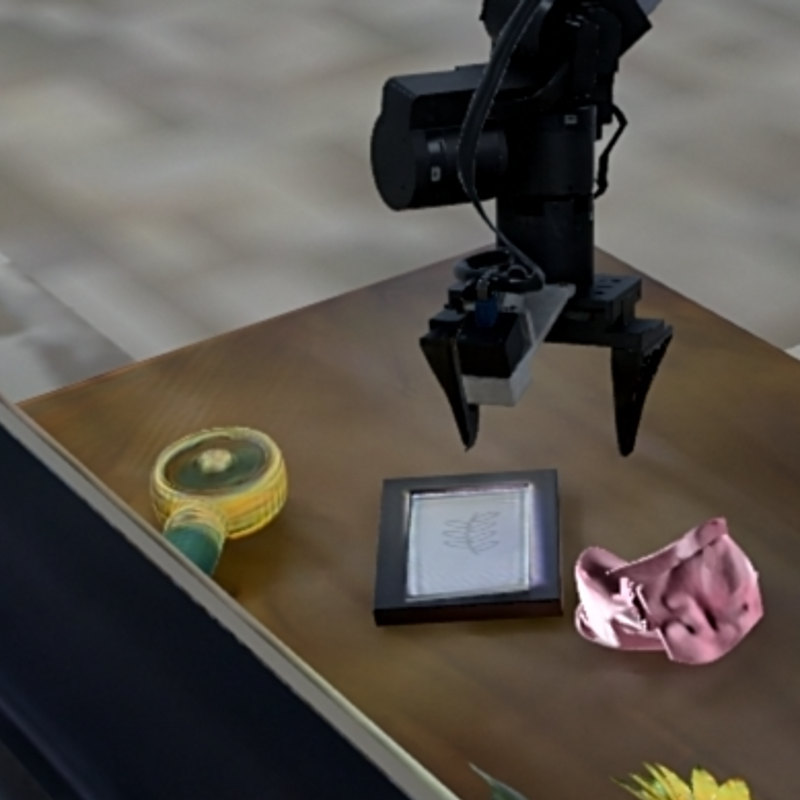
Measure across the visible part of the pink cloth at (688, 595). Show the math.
Actual size ≈ 10.6 cm
Endpoints: (576, 621), (756, 580)
Size in the image = sqrt((756 - 576)^2 + (621 - 580)^2) = 185 px
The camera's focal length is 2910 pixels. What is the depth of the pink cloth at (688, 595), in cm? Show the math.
Distance = focal length * actual size / size in the image = 2910 * 10.6 / 185 = 166.7 cm
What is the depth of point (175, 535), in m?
1.75
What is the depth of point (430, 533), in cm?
175.4
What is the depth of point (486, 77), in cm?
153.6
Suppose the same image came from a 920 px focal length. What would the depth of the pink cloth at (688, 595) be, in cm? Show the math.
Distance = focal length * actual size / size in the image = 920 * 10.6 / 185 = 52.7 cm
